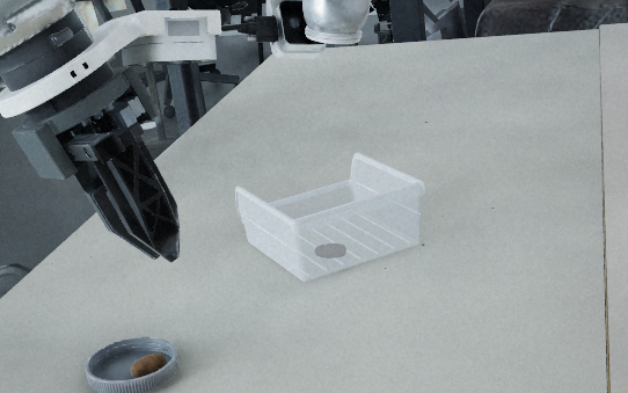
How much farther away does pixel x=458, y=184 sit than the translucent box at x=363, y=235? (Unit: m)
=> approximately 0.125m
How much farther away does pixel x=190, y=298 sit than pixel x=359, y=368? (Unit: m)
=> approximately 0.110m
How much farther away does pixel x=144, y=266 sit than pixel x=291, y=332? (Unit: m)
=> approximately 0.121m
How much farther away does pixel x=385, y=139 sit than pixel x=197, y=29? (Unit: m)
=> approximately 0.381m
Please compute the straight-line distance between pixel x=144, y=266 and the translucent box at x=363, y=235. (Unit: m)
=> approximately 0.159m
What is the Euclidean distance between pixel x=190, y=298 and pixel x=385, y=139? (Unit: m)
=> approximately 0.318m
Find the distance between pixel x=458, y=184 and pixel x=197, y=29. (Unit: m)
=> approximately 0.313m
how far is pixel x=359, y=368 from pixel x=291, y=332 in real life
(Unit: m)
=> approximately 0.063m
